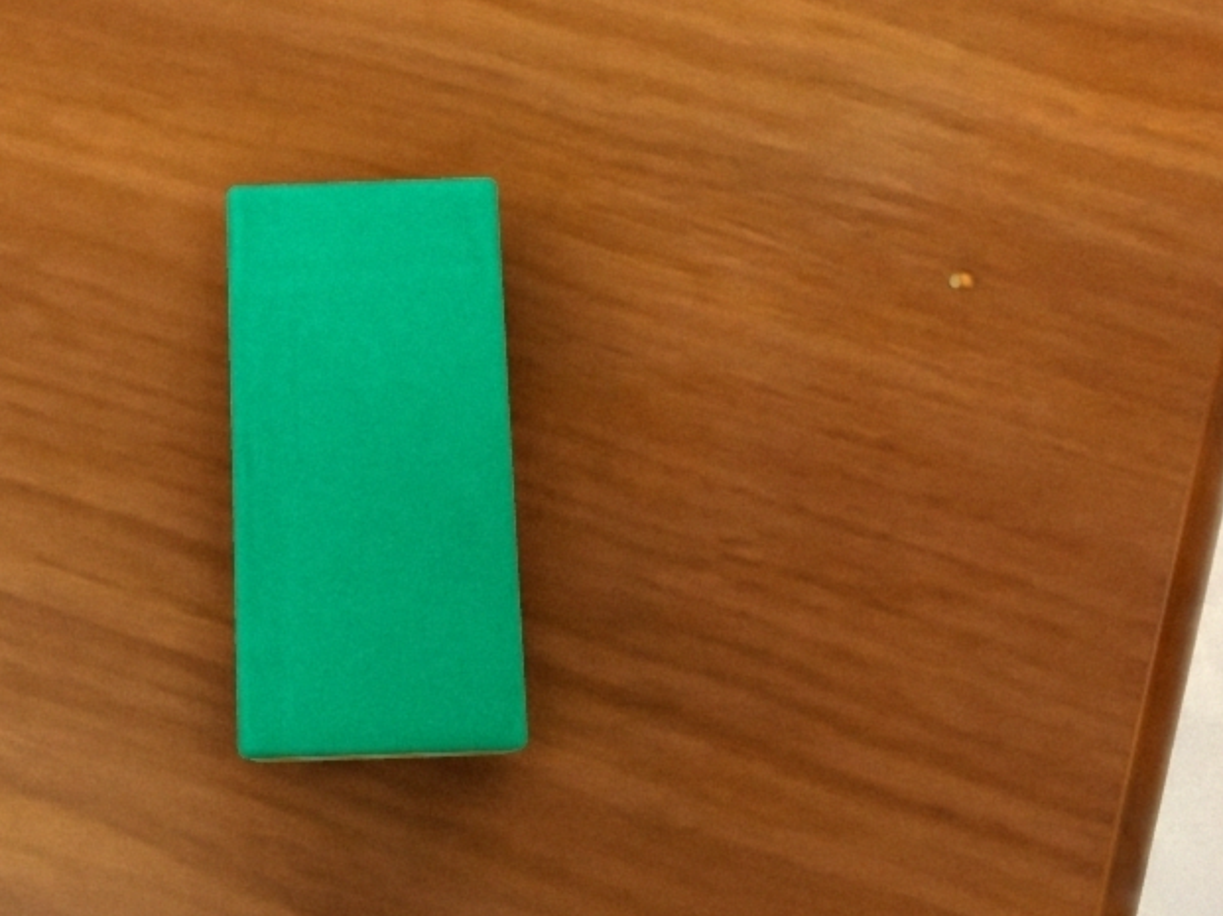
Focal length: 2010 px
The green rectangular arch block @ <347, 580> width, in metres? Just the number.
Answer:
0.029
Can you estimate how long the green rectangular arch block @ <347, 580> is, in metres? Just the number.
Answer:
0.060
